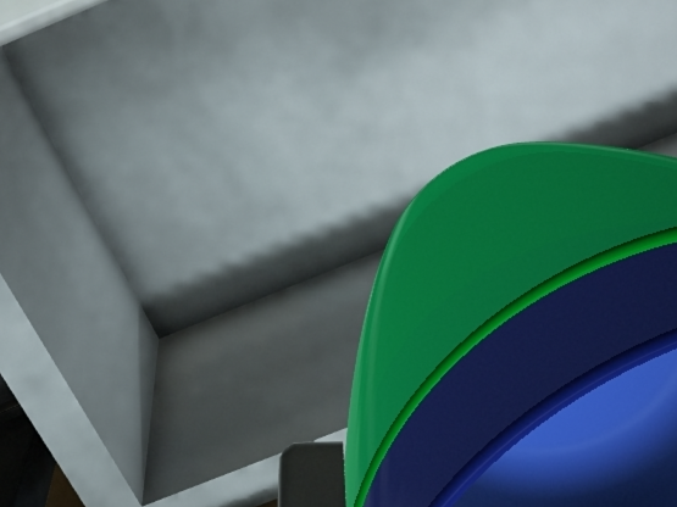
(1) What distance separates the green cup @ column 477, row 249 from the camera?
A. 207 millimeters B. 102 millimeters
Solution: B.
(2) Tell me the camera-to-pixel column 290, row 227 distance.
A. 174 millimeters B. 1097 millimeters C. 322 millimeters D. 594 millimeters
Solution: C.
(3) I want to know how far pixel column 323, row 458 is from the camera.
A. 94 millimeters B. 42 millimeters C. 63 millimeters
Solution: A.
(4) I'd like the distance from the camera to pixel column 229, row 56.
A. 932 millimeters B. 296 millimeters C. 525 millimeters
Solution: B.
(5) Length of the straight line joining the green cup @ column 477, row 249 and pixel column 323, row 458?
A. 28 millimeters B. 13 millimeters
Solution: A.
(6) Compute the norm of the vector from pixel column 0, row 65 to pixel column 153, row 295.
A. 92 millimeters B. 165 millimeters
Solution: A.
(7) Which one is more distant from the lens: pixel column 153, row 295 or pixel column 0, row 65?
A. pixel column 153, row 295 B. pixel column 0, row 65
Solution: A.
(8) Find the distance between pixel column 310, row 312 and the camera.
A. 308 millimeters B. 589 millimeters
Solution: A.
